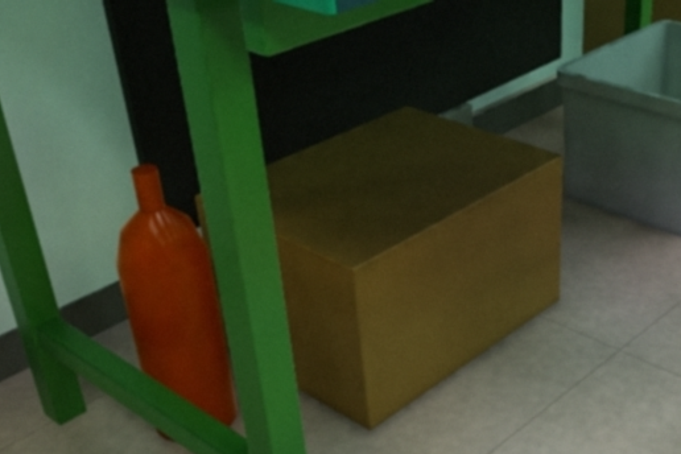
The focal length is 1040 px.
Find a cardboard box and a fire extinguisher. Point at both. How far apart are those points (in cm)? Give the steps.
Cardboard box: at (417, 192), depth ~ 169.1 cm
Fire extinguisher: at (162, 243), depth ~ 146.4 cm
Offset in the image plane ~ 35.7 cm
Depth offset = 169.1 - 146.4 = 22.7 cm
Distance = sqrt(offset in the image plane**2 + depth offset**2) = sqrt(35.7**2 + 22.7**2) = 42.3 cm
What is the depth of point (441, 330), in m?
1.698
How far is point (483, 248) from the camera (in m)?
1.714
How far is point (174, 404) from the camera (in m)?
1.402
